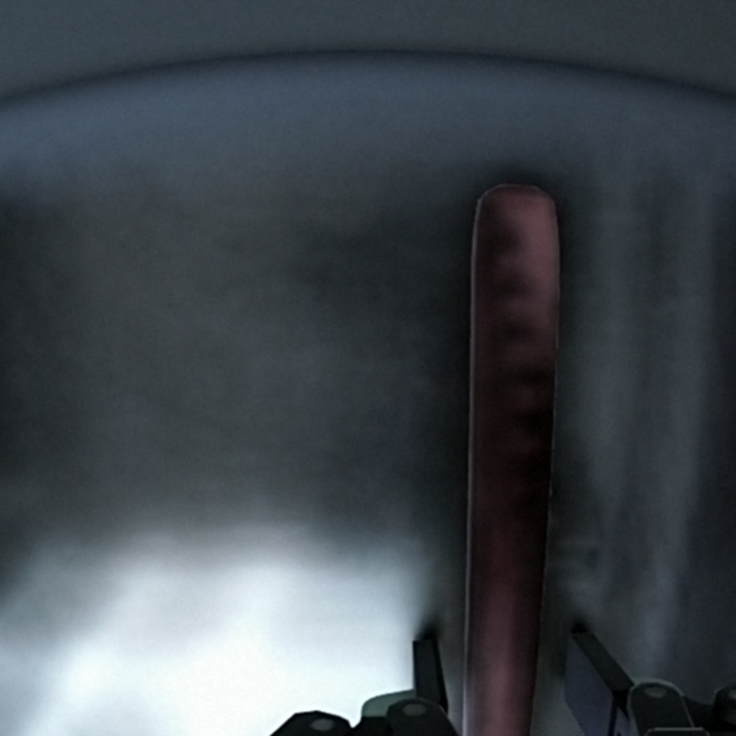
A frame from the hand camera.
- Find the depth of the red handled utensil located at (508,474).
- ~13.3 centimetres.
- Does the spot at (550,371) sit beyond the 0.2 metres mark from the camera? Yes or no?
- No.
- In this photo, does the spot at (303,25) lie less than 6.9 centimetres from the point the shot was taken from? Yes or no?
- No.
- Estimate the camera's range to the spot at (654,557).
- ~14.7 centimetres.
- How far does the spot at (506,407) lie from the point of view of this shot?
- ~13.2 centimetres.
